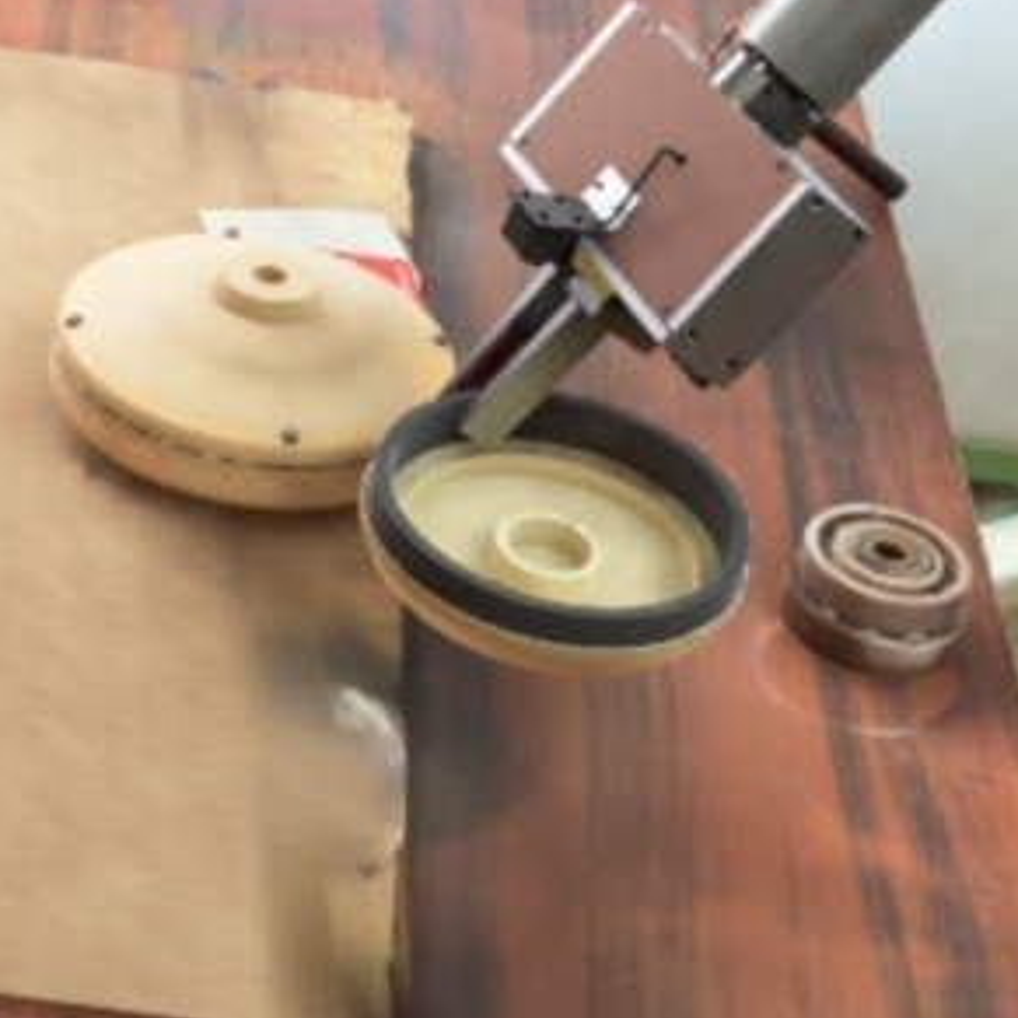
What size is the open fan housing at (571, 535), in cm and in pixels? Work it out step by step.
Actual span ≈ 15.3 cm
Endpoints: (363, 484), (748, 580)
Span in pixels = √((748 - 363)² + (580 - 484)²) = 397 px
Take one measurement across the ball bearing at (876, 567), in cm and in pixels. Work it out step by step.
Actual span ≈ 7.2 cm
Endpoints: (804, 543), (964, 596)
Span in pixels = √((964 - 804)² + (596 - 543)²) = 169 px
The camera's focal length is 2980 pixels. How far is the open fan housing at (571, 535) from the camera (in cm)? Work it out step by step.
Distance = focal length · actual span / span in pixels = 2980 · 15.3 / 397 = 114.8 cm
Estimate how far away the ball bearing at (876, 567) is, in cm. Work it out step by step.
Distance = focal length · actual span / span in pixels = 2980 · 7.2 / 169 = 127.0 cm
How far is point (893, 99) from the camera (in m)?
2.42
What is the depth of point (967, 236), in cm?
249.1
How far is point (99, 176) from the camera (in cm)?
153.5
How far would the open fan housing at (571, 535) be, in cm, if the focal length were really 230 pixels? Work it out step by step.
Distance = focal length · actual span / span in pixels = 230 · 15.3 / 397 = 8.9 cm
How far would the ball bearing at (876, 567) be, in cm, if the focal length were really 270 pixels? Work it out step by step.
Distance = focal length · actual span / span in pixels = 270 · 7.2 / 169 = 11.5 cm
